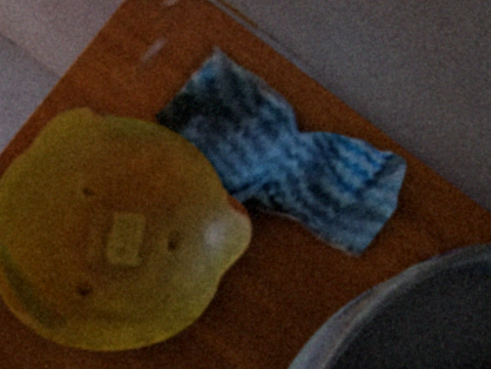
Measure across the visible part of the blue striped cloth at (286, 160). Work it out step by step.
Actual size ≈ 22.1 cm
Edge pixels: (177, 94), (386, 220)
Size in pixels = √((386 - 177)² + (220 - 94)²) = 244 px
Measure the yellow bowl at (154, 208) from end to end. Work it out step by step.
Actual size ≈ 19.2 cm
Edge pixels: (40, 334), (178, 133)
Size in pixels = √((178 - 40)² + (334 - 133)²) = 244 px
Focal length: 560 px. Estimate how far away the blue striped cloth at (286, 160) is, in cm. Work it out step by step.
Distance from the camera = focal length × actual size / size in pixels = 560 × 22.1 / 244 = 50.7 cm
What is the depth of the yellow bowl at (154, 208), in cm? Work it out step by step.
Distance from the camera = focal length × actual size / size in pixels = 560 × 19.2 / 244 = 44.1 cm
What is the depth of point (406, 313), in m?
0.39
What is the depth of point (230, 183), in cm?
49.3
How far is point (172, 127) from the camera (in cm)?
49.8
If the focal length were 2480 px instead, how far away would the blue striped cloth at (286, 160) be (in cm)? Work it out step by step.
Distance from the camera = focal length × actual size / size in pixels = 2480 × 22.1 / 244 = 224.6 cm
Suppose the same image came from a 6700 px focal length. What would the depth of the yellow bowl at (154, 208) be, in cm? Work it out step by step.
Distance from the camera = focal length × actual size / size in pixels = 6700 × 19.2 / 244 = 527.2 cm
